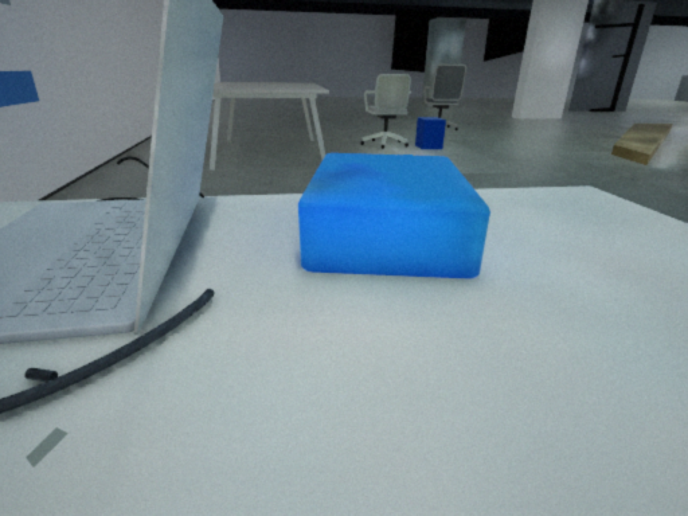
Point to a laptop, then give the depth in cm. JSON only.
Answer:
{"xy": [128, 255], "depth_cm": 45.5}

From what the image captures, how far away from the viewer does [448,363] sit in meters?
0.314

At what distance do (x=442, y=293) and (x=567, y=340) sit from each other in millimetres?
117

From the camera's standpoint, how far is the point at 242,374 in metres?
0.300

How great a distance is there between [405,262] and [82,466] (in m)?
0.315

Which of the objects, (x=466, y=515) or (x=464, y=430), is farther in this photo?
(x=464, y=430)

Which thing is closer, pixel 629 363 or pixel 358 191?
pixel 629 363

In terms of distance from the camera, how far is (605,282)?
438mm

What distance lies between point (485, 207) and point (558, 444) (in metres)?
0.234

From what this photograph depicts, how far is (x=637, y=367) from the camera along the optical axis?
1.029ft

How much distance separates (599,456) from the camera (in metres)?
0.241

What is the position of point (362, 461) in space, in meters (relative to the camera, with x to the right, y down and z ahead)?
(0.010, 0.117, 0.235)

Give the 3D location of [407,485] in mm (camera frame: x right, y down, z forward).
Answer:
(35, 123, 222)

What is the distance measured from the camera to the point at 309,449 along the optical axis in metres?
0.242

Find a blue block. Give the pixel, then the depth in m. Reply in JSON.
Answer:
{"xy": [363, 231], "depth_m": 0.424}

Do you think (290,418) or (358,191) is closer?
(290,418)

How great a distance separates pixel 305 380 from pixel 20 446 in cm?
17.2

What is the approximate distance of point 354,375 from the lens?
0.300 metres

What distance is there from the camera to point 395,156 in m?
0.646
